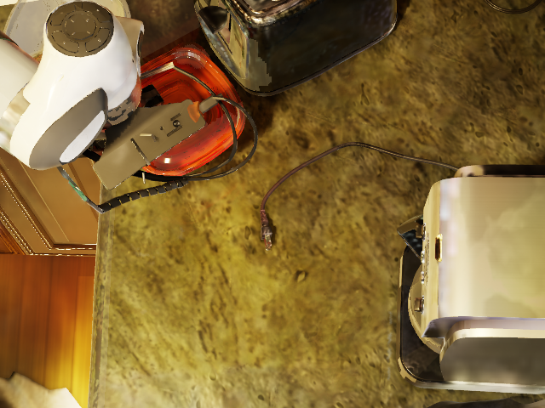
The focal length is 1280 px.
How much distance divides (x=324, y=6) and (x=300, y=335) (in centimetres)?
42.7

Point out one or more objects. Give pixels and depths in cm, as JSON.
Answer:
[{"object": "dark cord", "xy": [266, 237], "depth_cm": 169.6}]

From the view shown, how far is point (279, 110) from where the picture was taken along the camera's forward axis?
5.805 ft

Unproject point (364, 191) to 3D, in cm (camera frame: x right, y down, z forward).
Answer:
(12.4, -1.7, 173.4)

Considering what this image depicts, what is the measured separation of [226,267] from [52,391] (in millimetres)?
990

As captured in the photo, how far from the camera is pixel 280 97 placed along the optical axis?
5.823 ft

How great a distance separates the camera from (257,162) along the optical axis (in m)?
1.747

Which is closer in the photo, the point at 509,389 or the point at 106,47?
the point at 106,47

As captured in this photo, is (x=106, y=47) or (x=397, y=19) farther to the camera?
(x=397, y=19)

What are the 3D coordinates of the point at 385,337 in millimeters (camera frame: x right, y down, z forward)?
(147, 175, 1676)

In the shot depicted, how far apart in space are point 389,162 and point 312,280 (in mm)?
196

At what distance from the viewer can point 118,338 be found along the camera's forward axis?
1679mm

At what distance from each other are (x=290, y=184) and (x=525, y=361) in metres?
0.436

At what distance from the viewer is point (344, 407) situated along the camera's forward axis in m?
1.650

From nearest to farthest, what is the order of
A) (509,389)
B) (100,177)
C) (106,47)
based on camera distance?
(106,47), (100,177), (509,389)

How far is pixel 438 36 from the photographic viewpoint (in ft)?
5.901

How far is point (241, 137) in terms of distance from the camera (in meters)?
1.758

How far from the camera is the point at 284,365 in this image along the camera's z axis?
1.667 metres
